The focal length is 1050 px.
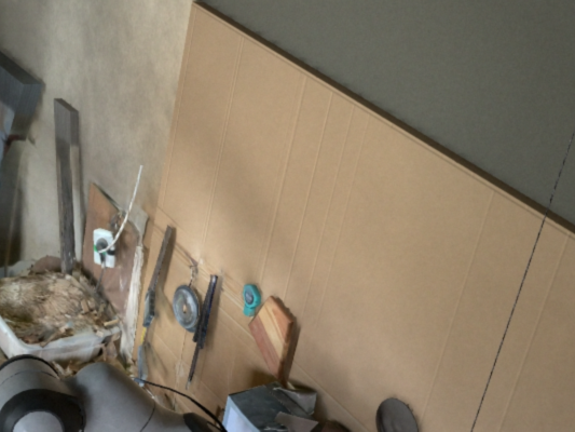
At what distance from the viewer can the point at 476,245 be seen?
1721mm

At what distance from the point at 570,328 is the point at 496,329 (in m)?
0.147

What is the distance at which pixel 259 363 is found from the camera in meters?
2.260

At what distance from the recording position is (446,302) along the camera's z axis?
1.788m

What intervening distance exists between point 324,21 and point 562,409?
867mm

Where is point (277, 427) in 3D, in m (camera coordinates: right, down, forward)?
(-0.019, 0.410, 2.036)

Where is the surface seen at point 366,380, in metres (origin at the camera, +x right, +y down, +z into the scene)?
(0.148, 0.310, 1.977)

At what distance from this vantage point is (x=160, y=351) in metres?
2.611

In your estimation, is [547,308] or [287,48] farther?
[287,48]

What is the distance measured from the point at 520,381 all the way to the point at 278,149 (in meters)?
0.722

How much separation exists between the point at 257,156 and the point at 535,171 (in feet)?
2.336

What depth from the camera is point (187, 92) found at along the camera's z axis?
2397 mm

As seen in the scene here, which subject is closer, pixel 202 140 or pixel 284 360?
pixel 284 360

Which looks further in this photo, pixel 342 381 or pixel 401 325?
pixel 342 381

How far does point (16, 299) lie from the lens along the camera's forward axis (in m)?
2.731

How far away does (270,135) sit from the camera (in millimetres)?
2153

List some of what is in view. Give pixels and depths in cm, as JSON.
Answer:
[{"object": "grinding wheel", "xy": [183, 298], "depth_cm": 245.2}, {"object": "wood scraps", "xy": [53, 293], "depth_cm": 275.0}, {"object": "cutting board", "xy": [273, 315], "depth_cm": 216.4}]

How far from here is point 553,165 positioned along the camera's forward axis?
1.619 meters
